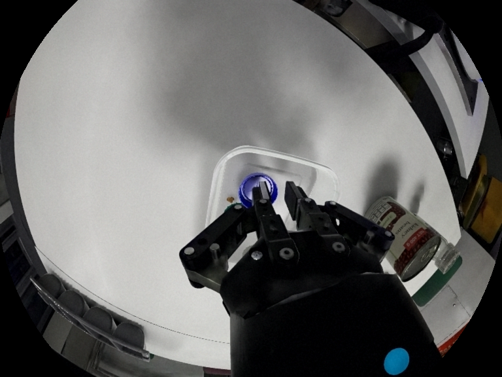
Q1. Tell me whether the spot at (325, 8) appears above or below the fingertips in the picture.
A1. above

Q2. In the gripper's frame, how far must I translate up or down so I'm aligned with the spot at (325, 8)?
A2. up: 10.9 inches

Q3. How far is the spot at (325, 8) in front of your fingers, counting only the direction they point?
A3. 4.7 inches

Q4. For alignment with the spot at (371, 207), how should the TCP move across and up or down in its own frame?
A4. right: 6.1 inches, down: 1.6 inches

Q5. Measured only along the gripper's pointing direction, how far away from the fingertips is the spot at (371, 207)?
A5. 0.8 inches

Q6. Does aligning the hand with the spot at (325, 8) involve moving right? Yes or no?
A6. yes

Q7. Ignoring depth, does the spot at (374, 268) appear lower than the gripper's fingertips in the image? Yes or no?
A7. yes

